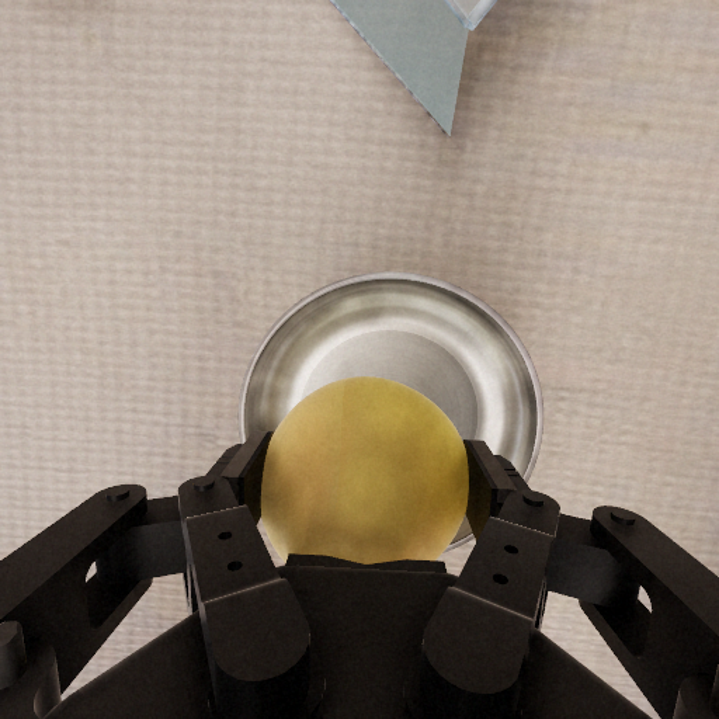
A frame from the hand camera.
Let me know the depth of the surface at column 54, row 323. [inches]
roughly 11.0 inches
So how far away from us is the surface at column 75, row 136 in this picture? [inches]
roughly 10.0 inches
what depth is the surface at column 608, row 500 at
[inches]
roughly 11.4 inches
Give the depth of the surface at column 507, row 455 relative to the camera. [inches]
roughly 7.9 inches
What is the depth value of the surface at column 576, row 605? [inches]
roughly 12.1 inches
